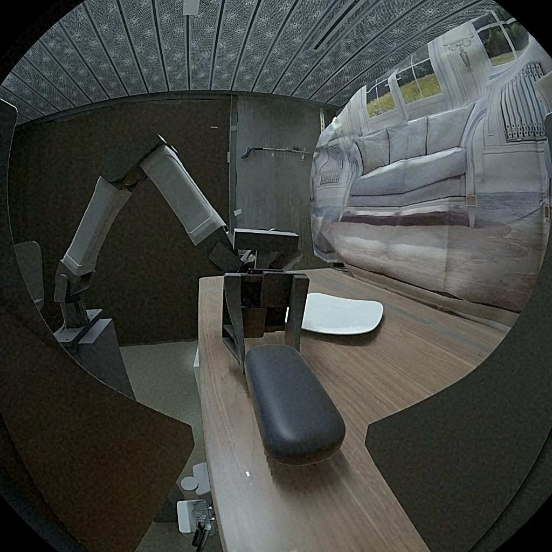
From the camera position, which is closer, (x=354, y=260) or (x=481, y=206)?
(x=481, y=206)

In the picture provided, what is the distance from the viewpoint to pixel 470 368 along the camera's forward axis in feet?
0.90

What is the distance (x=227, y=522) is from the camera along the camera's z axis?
112mm

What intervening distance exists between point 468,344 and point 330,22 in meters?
1.78

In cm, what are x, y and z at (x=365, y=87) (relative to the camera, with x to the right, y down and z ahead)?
(36.3, -76.3, 72.2)

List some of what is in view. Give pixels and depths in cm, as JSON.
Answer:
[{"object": "glasses case", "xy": [276, 399], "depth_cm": 18.0}, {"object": "white plate", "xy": [364, 317], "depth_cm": 49.3}]

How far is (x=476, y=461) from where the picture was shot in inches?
1.05

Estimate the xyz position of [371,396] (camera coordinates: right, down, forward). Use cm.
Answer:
(11.9, 15.0, 26.0)

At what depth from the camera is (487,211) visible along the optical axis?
363 mm

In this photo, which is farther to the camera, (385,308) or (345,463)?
(385,308)

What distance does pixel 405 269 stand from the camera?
2.005 ft

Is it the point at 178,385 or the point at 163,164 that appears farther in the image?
the point at 178,385

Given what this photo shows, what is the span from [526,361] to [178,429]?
99 mm

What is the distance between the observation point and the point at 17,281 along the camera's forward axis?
2.2cm

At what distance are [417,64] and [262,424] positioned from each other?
3.174ft

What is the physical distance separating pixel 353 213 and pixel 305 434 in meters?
0.90

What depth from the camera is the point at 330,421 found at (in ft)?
0.51

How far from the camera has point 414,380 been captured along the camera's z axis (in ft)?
0.91
